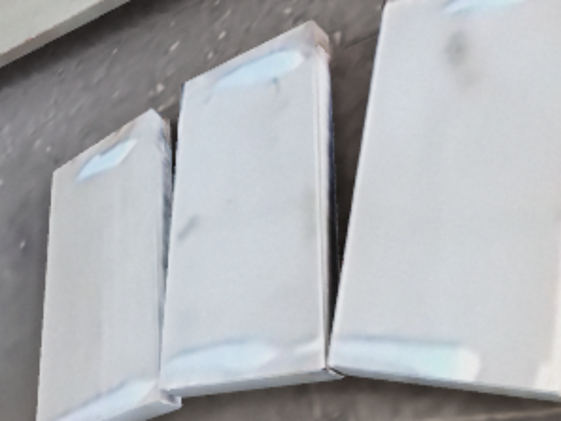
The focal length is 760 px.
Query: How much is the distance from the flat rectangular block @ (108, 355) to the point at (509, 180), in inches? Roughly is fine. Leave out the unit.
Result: 7
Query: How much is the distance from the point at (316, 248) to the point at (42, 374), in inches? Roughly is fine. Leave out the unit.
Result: 6
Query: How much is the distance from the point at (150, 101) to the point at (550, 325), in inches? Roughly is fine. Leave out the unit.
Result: 10
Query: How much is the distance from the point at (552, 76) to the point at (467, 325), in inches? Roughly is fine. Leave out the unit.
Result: 3
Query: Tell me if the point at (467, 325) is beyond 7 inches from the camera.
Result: Yes
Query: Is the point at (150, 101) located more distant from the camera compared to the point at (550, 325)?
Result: Yes
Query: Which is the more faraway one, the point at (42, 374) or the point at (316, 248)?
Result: point at (42, 374)
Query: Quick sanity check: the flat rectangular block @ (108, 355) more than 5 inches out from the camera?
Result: Yes
